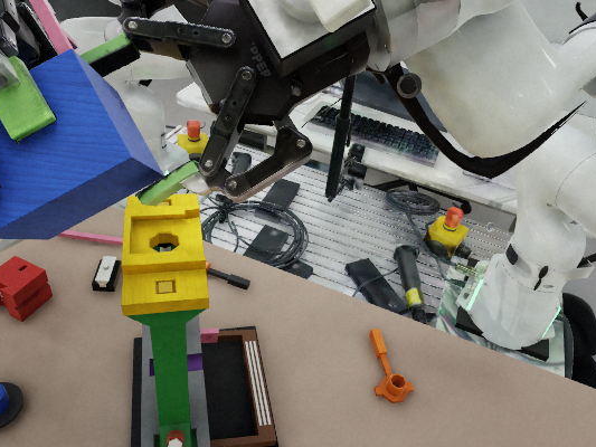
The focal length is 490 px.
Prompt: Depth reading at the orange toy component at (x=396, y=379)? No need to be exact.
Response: Maybe 68cm.

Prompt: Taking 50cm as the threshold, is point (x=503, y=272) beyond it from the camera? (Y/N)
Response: Y

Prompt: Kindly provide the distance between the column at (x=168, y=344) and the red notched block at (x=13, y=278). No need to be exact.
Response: It comes to 36cm.

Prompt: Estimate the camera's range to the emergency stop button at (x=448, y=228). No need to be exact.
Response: The emergency stop button at (x=448, y=228) sits about 111cm away.

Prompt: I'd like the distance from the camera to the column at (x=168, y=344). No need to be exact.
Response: Estimated at 44cm.

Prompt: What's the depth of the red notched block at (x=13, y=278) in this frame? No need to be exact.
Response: Looks like 68cm.

